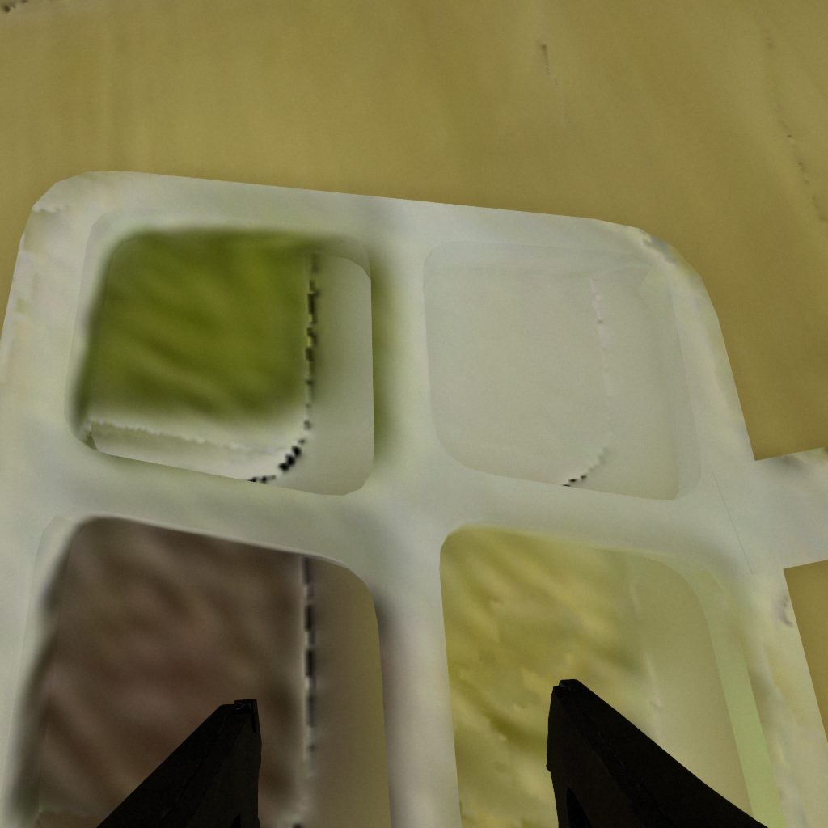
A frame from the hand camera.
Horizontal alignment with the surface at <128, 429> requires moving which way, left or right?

left

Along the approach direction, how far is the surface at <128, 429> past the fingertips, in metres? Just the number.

0.070

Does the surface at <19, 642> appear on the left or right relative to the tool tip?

left

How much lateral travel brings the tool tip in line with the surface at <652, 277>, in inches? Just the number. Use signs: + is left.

-2.5

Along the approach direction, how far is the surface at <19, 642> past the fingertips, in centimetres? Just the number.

3.0

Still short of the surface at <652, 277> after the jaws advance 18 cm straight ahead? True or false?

false

